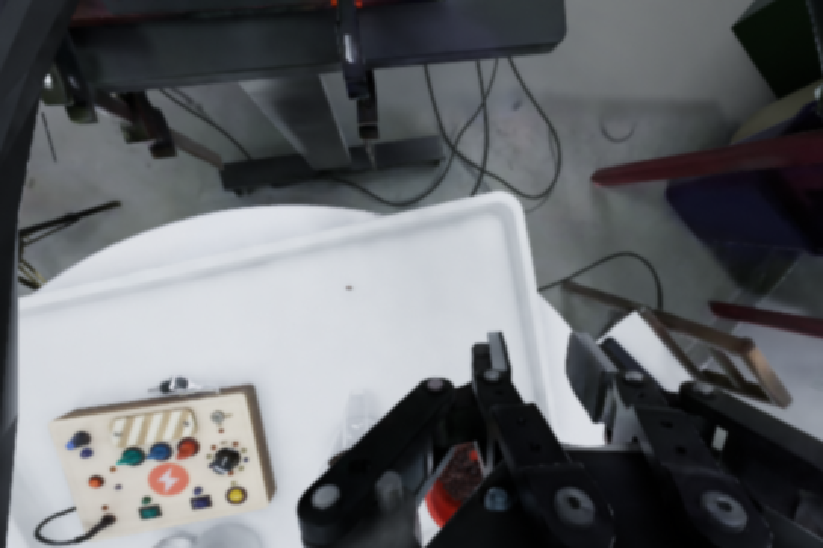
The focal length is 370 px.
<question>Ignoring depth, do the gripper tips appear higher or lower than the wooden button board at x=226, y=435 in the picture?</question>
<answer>In the picture, the gripper tips appear higher than the wooden button board at x=226, y=435.</answer>
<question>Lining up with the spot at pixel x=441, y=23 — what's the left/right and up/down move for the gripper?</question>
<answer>Move the gripper 5.3 centimeters left and 19.5 centimeters up.</answer>
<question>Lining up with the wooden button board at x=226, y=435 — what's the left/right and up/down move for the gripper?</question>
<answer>Move the gripper 30.0 centimeters left and 20.3 centimeters down.</answer>
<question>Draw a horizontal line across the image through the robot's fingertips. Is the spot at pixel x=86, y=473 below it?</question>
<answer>Yes.</answer>
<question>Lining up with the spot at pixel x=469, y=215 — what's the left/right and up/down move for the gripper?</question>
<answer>Move the gripper 2.4 centimeters left and 2.9 centimeters up.</answer>
